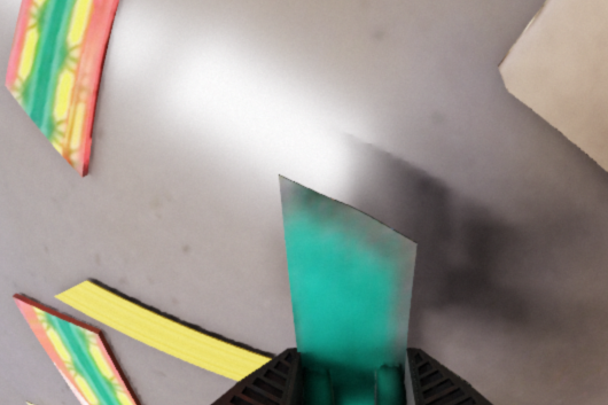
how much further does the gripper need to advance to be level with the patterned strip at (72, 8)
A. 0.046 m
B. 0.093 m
A
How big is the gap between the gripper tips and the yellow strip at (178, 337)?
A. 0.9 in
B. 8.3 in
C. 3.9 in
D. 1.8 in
C
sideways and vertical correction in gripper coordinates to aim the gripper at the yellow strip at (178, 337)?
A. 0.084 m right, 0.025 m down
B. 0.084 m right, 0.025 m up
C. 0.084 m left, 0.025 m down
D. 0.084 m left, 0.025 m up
C
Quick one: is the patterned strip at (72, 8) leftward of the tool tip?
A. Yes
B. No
A
